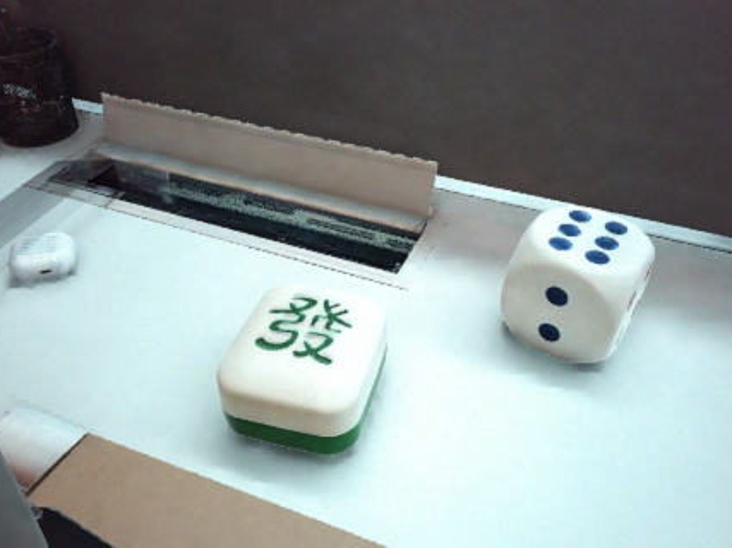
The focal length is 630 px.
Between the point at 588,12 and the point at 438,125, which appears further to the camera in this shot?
the point at 438,125

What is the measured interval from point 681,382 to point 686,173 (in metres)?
0.180

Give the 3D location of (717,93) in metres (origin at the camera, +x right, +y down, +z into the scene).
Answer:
(0.260, -0.134, 0.465)

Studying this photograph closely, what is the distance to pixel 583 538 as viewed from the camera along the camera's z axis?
342mm

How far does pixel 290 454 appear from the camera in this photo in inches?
15.07

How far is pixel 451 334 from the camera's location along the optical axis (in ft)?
1.523

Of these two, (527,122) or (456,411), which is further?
(527,122)

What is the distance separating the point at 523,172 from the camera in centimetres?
56.4

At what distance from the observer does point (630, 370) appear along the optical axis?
0.437 metres

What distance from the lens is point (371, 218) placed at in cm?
57.4

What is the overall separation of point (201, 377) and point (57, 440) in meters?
0.106

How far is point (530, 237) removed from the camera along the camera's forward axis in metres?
0.424

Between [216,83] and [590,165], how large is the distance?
1.220 ft

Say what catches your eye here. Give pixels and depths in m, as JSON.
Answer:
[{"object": "white die", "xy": [602, 269], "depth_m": 0.396}, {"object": "small white earphone case", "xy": [35, 264], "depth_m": 0.497}, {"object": "black cylindrical container", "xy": [24, 136], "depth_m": 0.674}]

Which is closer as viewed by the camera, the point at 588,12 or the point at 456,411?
the point at 456,411

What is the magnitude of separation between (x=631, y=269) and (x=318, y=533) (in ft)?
0.832

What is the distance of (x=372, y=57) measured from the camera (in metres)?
0.557

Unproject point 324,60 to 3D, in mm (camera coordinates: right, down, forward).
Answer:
(-38, -195, 578)
